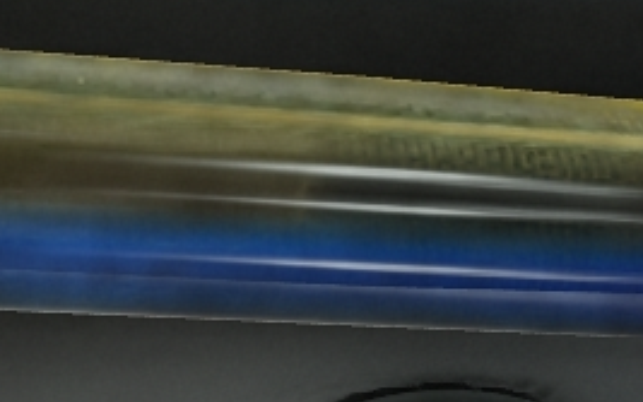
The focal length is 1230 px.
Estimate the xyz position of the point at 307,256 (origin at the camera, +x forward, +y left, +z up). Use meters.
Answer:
(0.076, 0.001, -0.003)

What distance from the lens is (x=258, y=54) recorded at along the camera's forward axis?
0.12 meters

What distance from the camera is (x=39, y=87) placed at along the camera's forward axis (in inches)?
2.97

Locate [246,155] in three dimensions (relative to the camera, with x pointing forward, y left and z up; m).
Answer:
(0.075, 0.005, 0.003)

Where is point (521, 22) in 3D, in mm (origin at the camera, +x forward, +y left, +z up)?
(125, -20, 18)

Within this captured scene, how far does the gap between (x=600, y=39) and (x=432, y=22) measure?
0.057ft

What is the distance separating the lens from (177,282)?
0.246ft

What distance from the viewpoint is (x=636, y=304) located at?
82mm

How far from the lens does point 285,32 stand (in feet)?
0.41

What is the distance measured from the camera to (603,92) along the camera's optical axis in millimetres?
130

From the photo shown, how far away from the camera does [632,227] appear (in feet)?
0.27

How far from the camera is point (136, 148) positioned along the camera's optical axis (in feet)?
0.24

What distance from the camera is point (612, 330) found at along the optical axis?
8.3 centimetres
